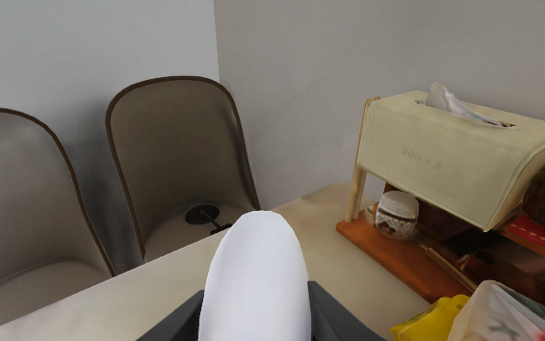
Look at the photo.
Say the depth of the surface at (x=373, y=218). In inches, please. 21.9in.
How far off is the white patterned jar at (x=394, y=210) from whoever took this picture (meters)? Approximately 0.481m.
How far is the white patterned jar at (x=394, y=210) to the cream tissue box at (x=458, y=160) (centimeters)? approx 16.7cm
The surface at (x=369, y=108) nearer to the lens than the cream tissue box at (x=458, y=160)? no
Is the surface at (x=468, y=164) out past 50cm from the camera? no
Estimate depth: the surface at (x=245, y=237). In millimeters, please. About 97mm.
